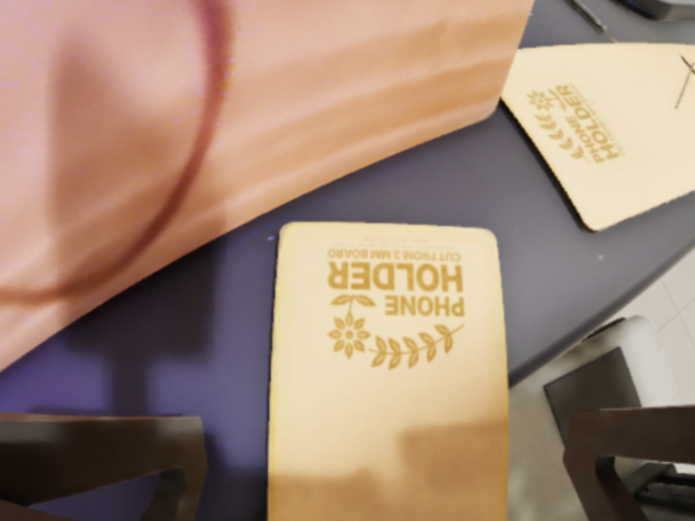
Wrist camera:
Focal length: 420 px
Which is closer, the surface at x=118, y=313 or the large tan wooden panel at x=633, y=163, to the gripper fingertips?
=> The surface at x=118, y=313.
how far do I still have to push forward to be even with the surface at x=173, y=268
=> 40mm.
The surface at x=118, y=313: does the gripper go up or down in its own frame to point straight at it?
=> Up.
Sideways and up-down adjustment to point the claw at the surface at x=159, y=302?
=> 69mm to the left, 29mm up.
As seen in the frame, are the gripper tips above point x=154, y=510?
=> Yes.
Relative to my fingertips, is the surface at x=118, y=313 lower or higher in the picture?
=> Higher.
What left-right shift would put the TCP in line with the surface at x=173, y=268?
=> 66mm to the left.
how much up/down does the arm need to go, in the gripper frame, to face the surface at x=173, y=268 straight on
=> 39mm up.
